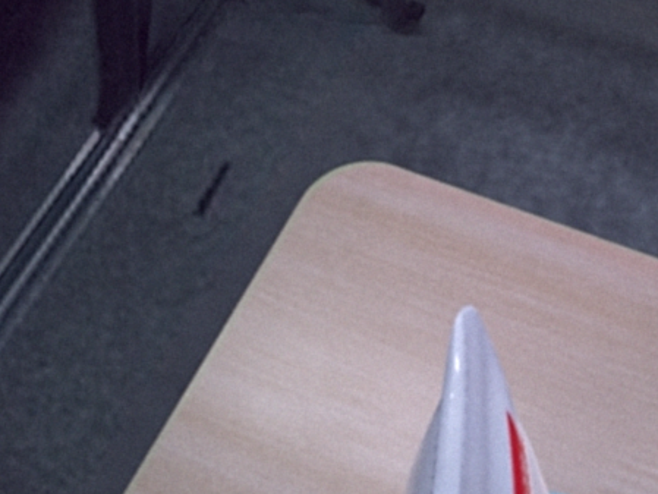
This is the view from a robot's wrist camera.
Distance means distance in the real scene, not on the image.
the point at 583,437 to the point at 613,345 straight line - 4 cm
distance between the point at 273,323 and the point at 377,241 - 5 cm
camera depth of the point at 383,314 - 28 cm
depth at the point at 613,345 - 25 cm
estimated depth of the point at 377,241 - 30 cm
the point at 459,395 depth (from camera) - 7 cm
